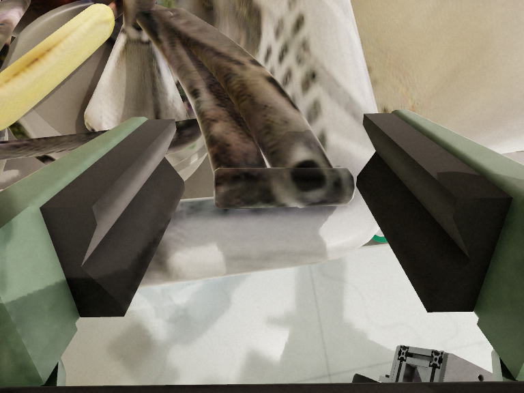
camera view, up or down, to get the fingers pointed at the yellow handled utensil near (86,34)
Up
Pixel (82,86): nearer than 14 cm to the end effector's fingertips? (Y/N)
N
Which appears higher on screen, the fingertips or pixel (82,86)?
Pixel (82,86)
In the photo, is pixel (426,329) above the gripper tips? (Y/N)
N
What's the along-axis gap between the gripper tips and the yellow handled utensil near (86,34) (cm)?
Approx. 11.2 cm
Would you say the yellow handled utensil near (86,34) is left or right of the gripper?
Left
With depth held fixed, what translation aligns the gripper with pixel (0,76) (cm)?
12.7 cm left, then 1.1 cm up
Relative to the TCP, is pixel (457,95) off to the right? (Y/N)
Y
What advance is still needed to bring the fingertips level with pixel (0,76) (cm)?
Approx. 7.4 cm
